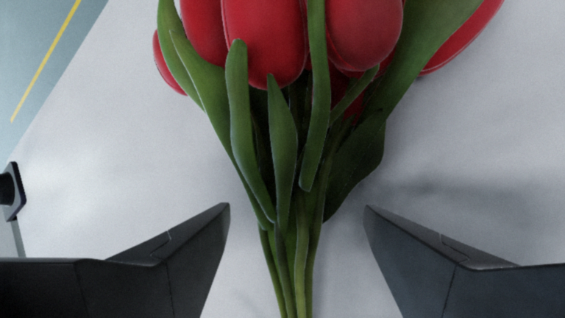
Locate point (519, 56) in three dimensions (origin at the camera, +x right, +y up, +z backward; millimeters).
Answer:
(102, 44, -101)

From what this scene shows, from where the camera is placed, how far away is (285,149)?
0.282 ft

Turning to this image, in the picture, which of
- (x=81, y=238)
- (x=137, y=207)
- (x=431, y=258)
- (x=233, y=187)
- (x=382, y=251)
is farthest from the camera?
(x=81, y=238)

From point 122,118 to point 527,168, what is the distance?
0.30 meters

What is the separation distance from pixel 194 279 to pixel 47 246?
401 mm

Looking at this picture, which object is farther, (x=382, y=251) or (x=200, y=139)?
(x=200, y=139)

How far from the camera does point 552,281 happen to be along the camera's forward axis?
0.130ft

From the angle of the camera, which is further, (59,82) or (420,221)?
(59,82)

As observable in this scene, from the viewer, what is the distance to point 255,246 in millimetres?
167

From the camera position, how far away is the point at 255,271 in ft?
0.55

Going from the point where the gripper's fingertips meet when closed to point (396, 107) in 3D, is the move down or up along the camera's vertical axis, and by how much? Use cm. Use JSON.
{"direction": "up", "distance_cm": 5.3}

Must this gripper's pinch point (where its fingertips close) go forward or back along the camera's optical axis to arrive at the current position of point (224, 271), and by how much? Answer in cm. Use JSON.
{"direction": "forward", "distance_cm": 7.0}

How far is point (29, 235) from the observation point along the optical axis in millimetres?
355

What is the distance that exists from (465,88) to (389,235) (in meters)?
0.08

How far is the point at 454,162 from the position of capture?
0.370ft

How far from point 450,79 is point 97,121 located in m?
0.32

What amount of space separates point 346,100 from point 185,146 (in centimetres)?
15.0

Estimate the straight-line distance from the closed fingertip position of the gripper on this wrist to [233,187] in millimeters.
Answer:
77

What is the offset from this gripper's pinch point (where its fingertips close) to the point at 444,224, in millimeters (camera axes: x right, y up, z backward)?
(73, -6, -5)

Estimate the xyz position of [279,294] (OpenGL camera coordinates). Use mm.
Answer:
(-2, -70, -121)

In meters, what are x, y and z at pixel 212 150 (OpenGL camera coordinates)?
(-0.055, 0.007, -0.183)

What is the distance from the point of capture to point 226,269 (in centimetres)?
18.0

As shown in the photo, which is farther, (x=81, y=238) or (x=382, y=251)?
(x=81, y=238)

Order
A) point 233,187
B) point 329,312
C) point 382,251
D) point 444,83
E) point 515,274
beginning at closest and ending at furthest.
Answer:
point 515,274 < point 382,251 < point 444,83 < point 329,312 < point 233,187

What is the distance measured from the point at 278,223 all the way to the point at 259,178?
2.4 centimetres

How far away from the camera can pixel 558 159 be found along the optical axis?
9.7 cm

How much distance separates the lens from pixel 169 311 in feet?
0.20
